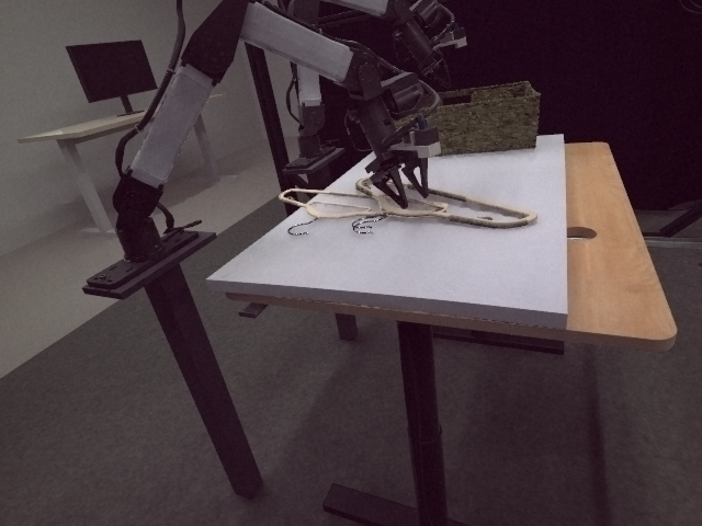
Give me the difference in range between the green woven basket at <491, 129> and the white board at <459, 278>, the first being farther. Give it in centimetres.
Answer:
46.0 centimetres
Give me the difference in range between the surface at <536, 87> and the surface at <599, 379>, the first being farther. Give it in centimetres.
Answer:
72.5 centimetres
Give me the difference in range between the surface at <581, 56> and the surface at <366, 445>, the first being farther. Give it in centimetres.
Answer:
64.4 centimetres
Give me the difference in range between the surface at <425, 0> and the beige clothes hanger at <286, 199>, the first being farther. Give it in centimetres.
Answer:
19.8 centimetres
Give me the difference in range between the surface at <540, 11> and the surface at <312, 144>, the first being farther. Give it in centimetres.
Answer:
59.5 centimetres
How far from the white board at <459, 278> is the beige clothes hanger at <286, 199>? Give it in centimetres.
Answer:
50.6 centimetres
